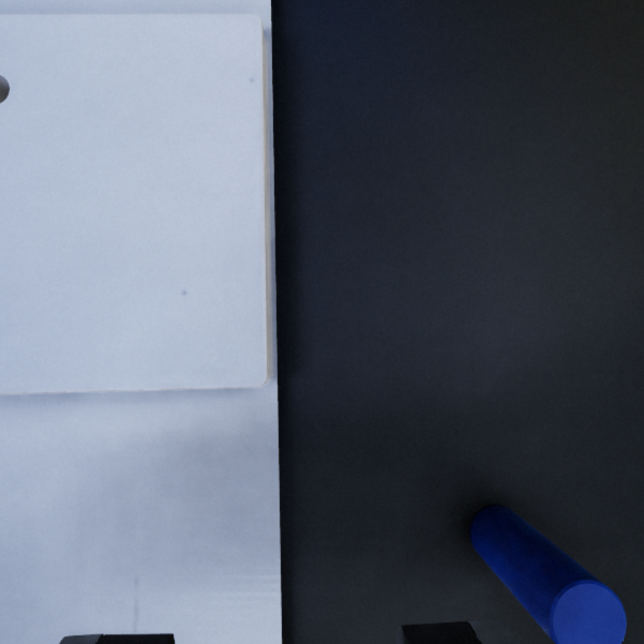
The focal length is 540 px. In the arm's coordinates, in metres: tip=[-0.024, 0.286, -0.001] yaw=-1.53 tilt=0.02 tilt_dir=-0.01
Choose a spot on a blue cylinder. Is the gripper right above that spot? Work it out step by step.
Blue cylinder: pixel (600, 618)
Going straight down, the gripper lands at: (285, 497)
Gap right in the image: about 0.065 m
Gap up in the image: about -0.011 m
Image right, in the arm's axes = (cos(yaw), sin(yaw)) = (cos(-1.53), sin(-1.53)) = (0.041, -0.999)
Image up, in the arm's axes = (-sin(yaw), cos(yaw)) = (0.999, 0.041)
Move = gap right * image right + gap up * image up = 0.065 * (0.041, -0.999) + (-0.011) * (0.999, 0.041) = (-0.008, -0.065) m
New position = tip + move = (-0.024, 0.286) + (-0.008, -0.065) = (-0.032, 0.221) m
Length of the move = sqrt((-0.008)^2 + (-0.065)^2) = 0.065 m
Lined up (within 0.02 m)? 0.065 >= 0.02, so no
